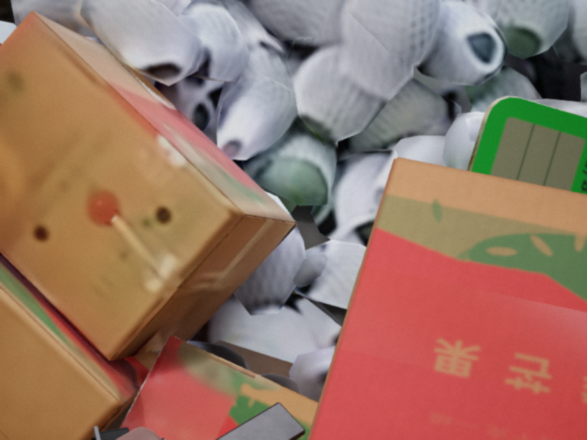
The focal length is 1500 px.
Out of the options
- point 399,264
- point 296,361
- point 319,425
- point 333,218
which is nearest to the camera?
point 319,425

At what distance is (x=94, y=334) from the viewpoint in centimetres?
149.5

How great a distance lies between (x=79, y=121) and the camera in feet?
4.960

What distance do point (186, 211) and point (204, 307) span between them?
22.9 cm

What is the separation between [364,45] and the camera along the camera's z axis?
186.7 centimetres

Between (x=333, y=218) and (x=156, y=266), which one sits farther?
(x=333, y=218)

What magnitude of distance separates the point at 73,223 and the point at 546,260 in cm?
81.4

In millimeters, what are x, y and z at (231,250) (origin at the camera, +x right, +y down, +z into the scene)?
(-65, 32, 1560)

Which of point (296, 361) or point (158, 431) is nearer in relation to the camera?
point (158, 431)

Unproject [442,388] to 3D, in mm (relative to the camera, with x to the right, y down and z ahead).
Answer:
(72, 82, 727)

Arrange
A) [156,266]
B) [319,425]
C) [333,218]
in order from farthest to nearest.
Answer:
[333,218], [156,266], [319,425]

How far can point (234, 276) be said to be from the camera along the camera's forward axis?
1.692 metres

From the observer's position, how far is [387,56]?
1.859 metres

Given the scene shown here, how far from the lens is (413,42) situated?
1837mm

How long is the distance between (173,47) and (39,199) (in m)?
0.309

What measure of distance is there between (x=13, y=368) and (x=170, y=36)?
0.489 metres

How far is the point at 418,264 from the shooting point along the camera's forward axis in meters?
0.772

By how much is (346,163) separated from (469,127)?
20.3 centimetres

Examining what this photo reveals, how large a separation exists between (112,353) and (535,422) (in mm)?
832

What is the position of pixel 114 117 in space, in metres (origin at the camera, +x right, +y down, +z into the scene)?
(-0.180, -0.103, 1.506)

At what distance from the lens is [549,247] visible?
0.777 metres

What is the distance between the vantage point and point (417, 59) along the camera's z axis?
1854 mm

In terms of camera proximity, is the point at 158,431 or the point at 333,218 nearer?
the point at 158,431
